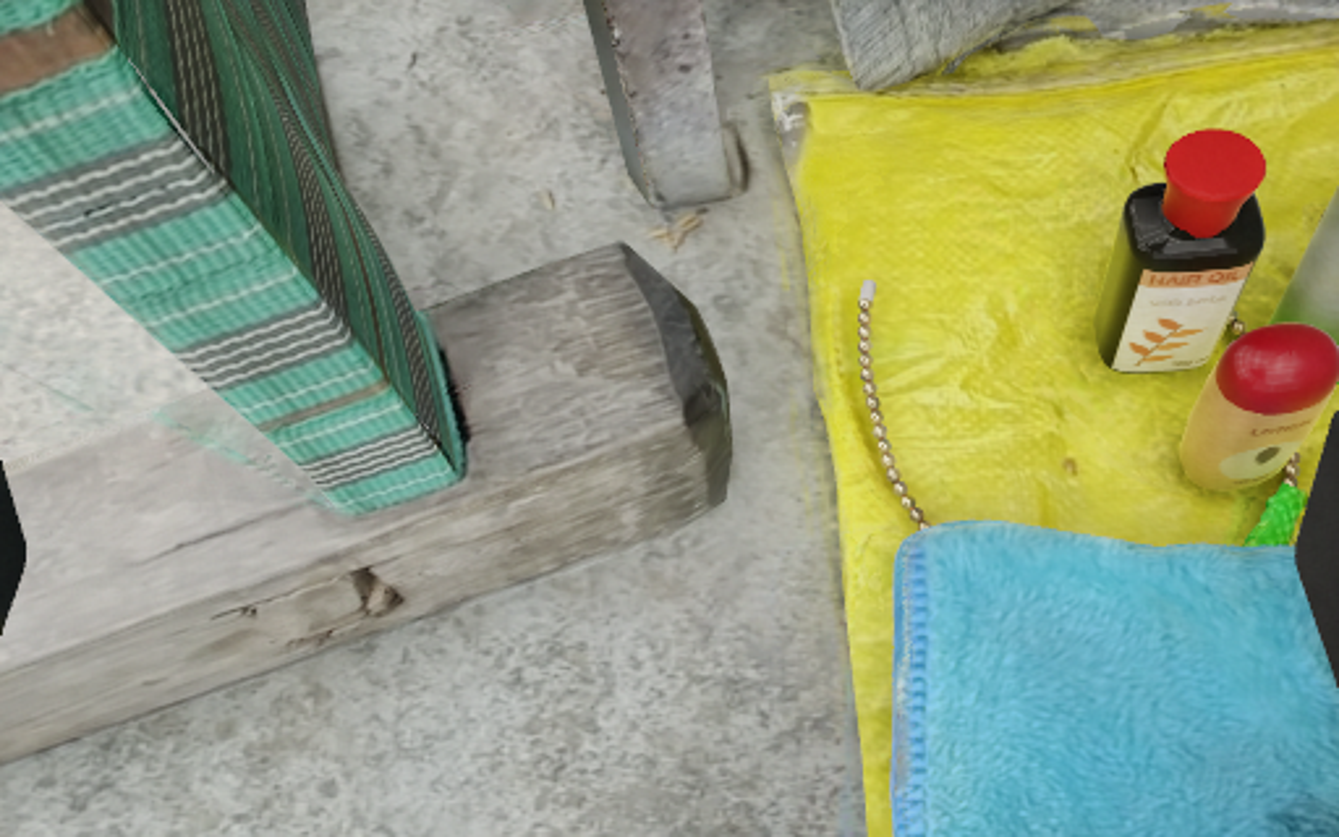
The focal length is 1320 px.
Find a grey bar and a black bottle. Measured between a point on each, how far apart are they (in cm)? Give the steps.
Grey bar: at (662, 71), depth ~ 48.5 cm
Black bottle: at (1144, 320), depth ~ 45.4 cm
Offset across the image ~ 19.0 cm
Depth offset = 48.5 - 45.4 = 3.1 cm
Straight-line distance = sqrt(offset across the image**2 + depth offset**2) = sqrt(19.0**2 + 3.1**2) = 19.3 cm
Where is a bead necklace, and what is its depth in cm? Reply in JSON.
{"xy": [864, 343], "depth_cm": 47.9}
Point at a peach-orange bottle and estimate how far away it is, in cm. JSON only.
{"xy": [1225, 445], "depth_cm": 43.1}
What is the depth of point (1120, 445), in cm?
47.9
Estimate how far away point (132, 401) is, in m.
0.55
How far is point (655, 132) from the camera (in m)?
0.51
